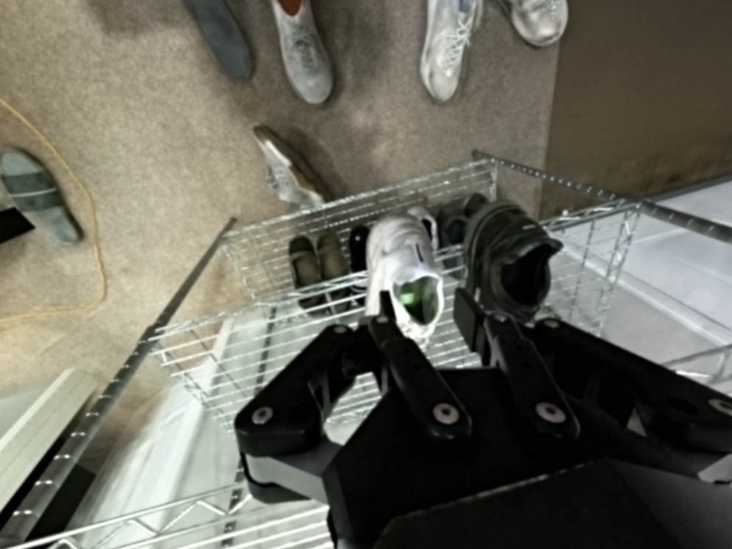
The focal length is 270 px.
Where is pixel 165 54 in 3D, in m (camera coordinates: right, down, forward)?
(-0.520, -0.571, 0.705)

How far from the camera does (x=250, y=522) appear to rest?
0.57 metres

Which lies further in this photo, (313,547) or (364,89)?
(364,89)

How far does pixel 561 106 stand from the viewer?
925mm

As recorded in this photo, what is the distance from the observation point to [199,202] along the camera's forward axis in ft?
2.98

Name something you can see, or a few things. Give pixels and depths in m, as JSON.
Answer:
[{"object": "grey sneaker", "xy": [282, 172], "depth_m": 0.805}, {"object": "grey slide sandal", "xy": [24, 182], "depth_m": 0.755}, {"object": "wire rack", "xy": [11, 537], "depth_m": 0.254}, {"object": "dark insole", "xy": [237, 63], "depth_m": 0.731}, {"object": "brown sandal", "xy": [328, 256], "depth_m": 0.894}]

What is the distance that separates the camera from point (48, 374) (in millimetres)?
1180

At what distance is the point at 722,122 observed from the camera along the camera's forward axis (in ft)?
3.44

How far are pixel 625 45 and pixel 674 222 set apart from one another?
84.4 centimetres

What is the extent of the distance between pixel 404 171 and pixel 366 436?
985 millimetres

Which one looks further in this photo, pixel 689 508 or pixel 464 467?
pixel 464 467

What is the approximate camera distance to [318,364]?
0.10 m

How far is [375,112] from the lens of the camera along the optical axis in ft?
2.79

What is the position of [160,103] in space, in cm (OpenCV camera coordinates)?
(-57.2, -47.5, 75.6)

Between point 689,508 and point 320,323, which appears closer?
point 689,508

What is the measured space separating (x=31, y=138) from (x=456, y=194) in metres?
1.30

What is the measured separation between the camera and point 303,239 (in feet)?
2.66

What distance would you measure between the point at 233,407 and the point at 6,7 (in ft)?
3.65
